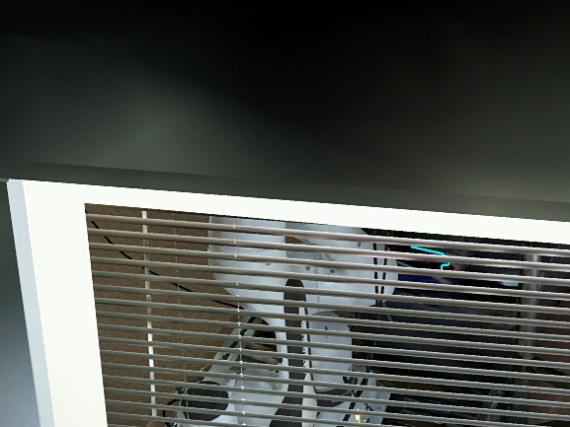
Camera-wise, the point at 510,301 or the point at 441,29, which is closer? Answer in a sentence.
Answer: The point at 441,29 is the nearer one.
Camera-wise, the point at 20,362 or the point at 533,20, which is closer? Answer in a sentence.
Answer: The point at 533,20 is the nearer one.
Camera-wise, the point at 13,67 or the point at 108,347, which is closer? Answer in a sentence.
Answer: The point at 13,67 is the nearer one.
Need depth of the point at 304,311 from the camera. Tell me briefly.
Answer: Roughly 303 cm from the viewpoint.
